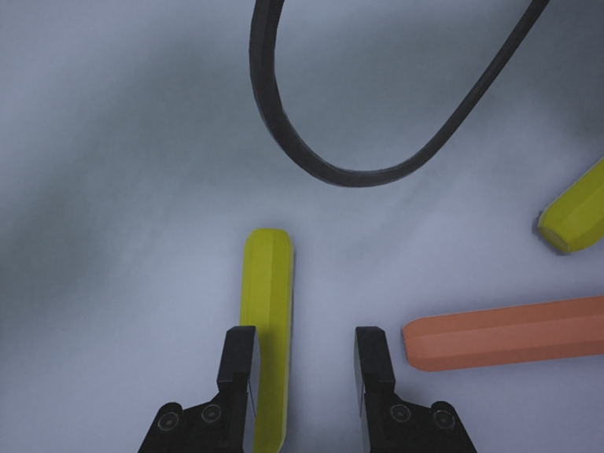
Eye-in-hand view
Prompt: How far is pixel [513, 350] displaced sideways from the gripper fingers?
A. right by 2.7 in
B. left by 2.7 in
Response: A.

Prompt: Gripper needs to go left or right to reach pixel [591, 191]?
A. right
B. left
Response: A.

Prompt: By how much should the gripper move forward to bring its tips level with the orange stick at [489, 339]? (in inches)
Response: 0.4 in

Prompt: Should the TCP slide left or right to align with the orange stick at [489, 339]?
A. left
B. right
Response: B.

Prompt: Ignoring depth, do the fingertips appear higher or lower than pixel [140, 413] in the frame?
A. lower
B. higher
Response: B.

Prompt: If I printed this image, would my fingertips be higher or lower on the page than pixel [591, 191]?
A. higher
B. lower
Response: B.

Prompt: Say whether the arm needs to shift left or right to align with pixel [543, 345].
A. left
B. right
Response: B.

